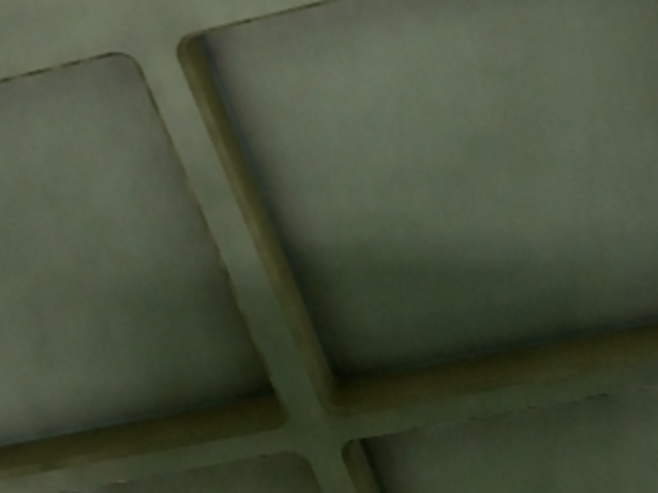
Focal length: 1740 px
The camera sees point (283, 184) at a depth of 98 millimeters.
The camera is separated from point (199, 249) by 101 millimeters.
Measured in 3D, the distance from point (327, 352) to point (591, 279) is 16 millimeters.
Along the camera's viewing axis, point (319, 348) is 104 millimeters out.
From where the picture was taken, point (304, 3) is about 87 millimeters away.
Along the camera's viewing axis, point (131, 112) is 96 millimeters out.
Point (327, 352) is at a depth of 104 millimeters.
